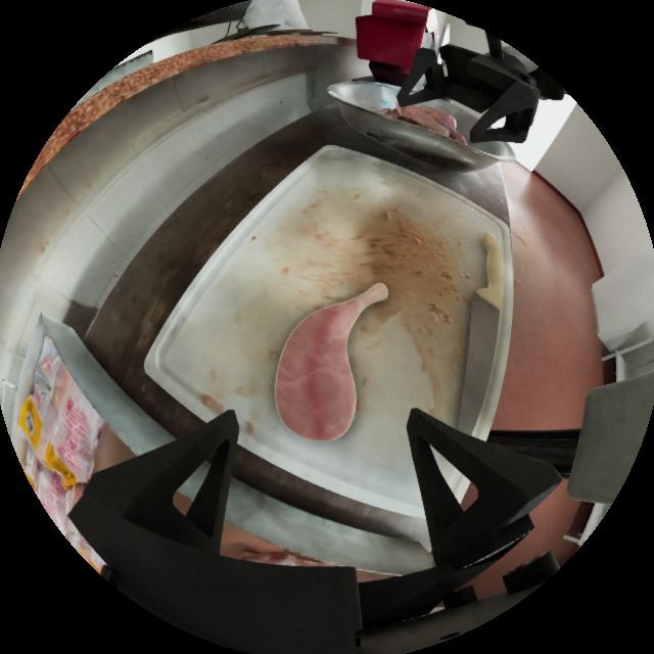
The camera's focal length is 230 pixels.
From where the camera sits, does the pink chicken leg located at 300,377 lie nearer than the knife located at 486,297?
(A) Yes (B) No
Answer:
(A) Yes
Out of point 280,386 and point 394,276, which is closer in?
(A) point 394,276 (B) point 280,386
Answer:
(B) point 280,386
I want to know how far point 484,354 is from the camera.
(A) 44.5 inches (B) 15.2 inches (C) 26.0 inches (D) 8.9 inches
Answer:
(D) 8.9 inches
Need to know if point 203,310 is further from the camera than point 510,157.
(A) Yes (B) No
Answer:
(B) No
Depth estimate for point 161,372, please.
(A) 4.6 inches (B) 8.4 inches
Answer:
(B) 8.4 inches
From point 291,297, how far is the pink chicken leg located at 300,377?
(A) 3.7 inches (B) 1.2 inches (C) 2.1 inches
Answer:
(A) 3.7 inches
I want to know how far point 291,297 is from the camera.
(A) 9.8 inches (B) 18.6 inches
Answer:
(A) 9.8 inches
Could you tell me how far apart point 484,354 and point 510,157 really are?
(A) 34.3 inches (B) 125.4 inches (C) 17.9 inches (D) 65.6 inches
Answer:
(C) 17.9 inches
